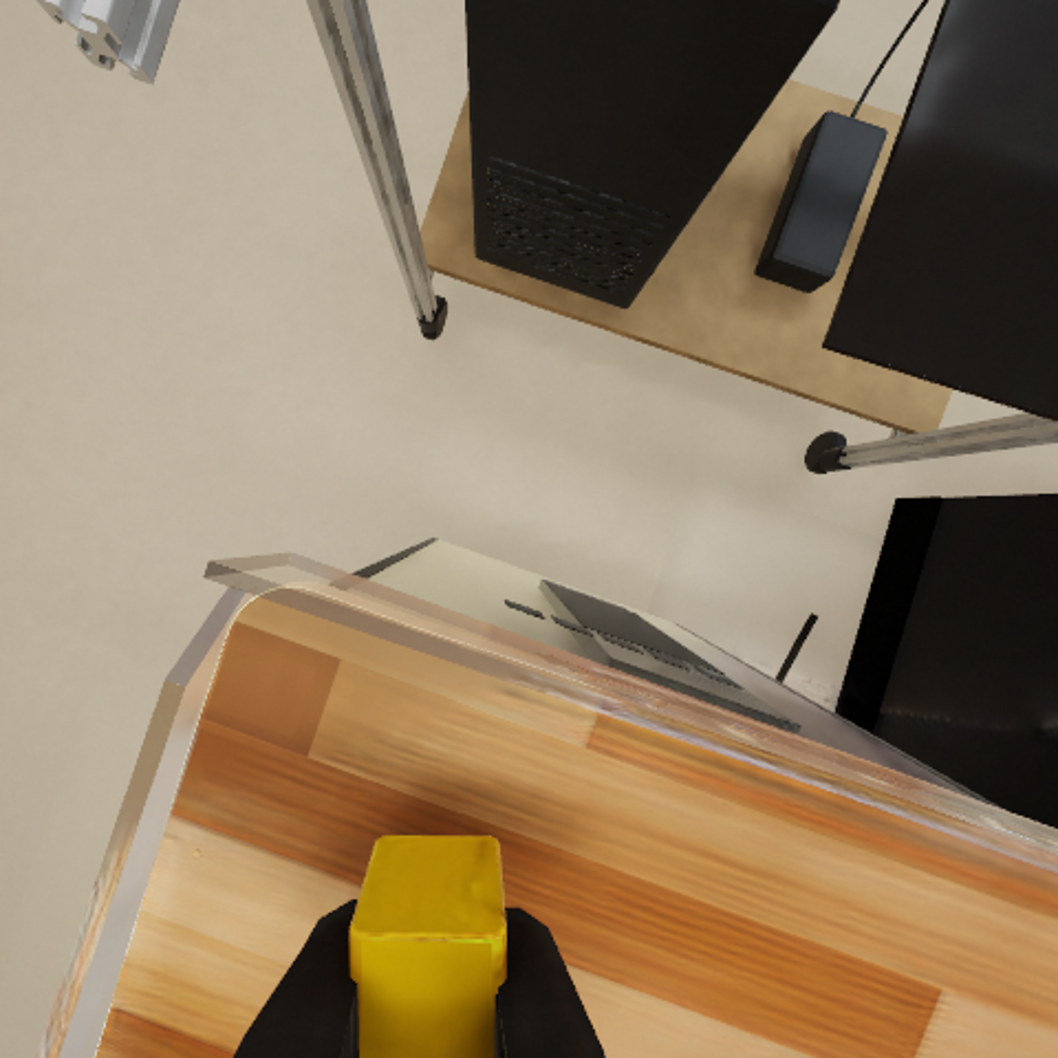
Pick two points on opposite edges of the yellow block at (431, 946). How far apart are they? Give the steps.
True size ≈ 2.8 cm
Edge pixels: (351, 946), (506, 946)
Size in pixels = 506 - 351 = 155 px
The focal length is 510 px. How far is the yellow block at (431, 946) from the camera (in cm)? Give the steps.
Distance from the camera = focal length * true size / size in pixels = 510 * 2.8 / 155 = 9.2 cm
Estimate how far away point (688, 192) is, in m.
0.319
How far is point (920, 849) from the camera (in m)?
0.142
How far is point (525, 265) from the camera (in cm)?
47.8
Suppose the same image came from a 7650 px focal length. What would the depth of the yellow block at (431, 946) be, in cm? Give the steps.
Distance from the camera = focal length * true size / size in pixels = 7650 * 2.8 / 155 = 138.2 cm
